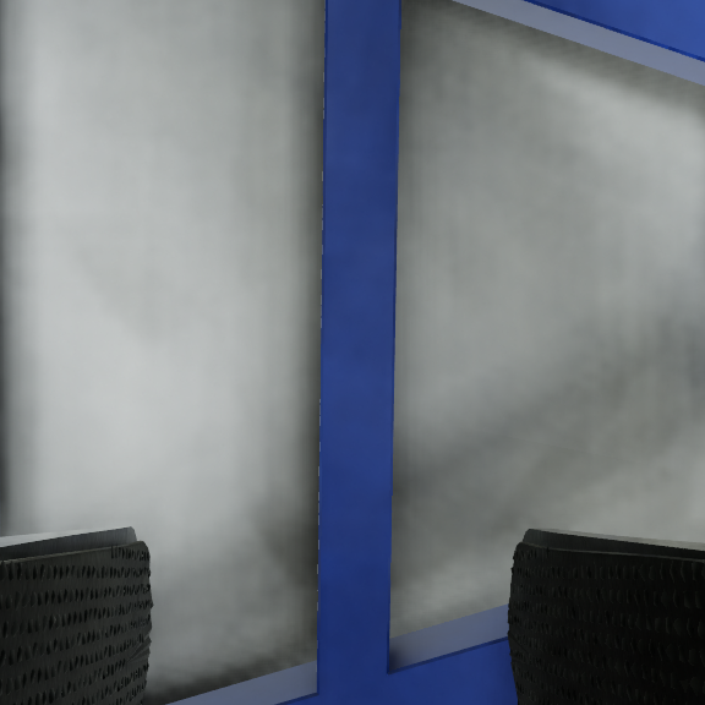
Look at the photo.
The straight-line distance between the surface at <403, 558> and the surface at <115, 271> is 5.2 cm.
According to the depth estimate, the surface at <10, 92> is 12.6 cm from the camera.
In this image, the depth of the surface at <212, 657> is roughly 13.8 cm.
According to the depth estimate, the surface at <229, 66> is 13.1 cm from the camera.
